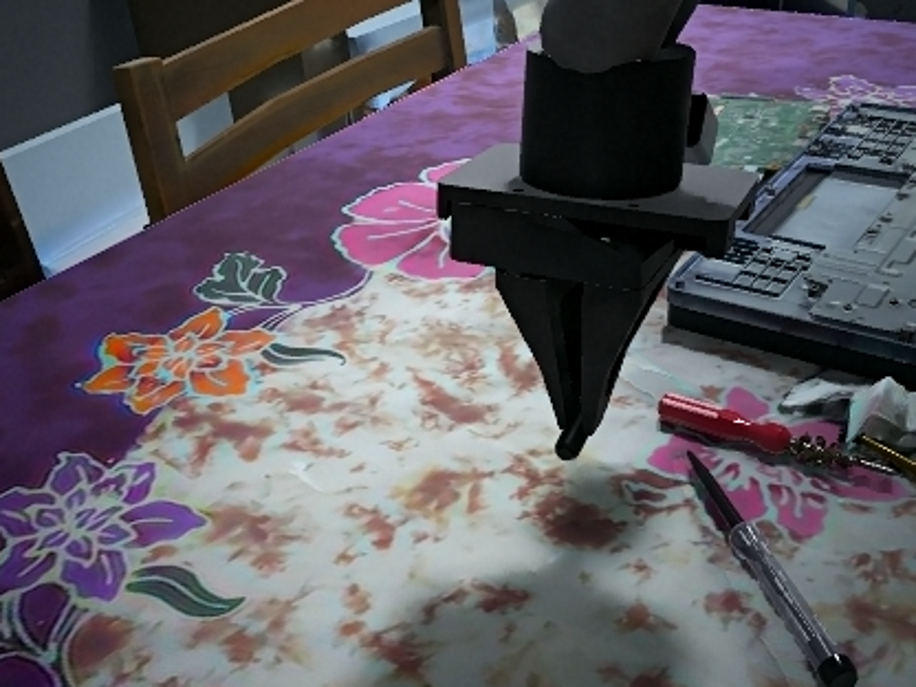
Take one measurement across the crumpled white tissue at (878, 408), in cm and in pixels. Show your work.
Actual size ≈ 2.5 cm
Opposite edges: (878, 437), (879, 381)
Size in pixels = √((879 − 878)² + (437 − 381)²) = 56 px
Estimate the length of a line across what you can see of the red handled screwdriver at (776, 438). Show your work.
Actual size ≈ 10.6 cm
Opposite edges: (658, 404), (900, 475)
Size in pixels = √((900 − 658)² + (475 − 404)²) = 252 px
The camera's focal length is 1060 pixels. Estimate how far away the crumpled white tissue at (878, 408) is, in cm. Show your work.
Depth = focal length × actual size / size in pixels = 1060 × 2.5 / 56 = 47.3 cm
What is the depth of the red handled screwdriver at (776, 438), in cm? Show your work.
Depth = focal length × actual size / size in pixels = 1060 × 10.6 / 252 = 44.6 cm
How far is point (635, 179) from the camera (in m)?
0.352
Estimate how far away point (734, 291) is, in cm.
55.5
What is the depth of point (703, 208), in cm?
34.6
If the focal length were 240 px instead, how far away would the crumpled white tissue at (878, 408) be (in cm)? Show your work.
Depth = focal length × actual size / size in pixels = 240 × 2.5 / 56 = 10.7 cm
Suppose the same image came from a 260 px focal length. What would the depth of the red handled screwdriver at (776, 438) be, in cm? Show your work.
Depth = focal length × actual size / size in pixels = 260 × 10.6 / 252 = 10.9 cm
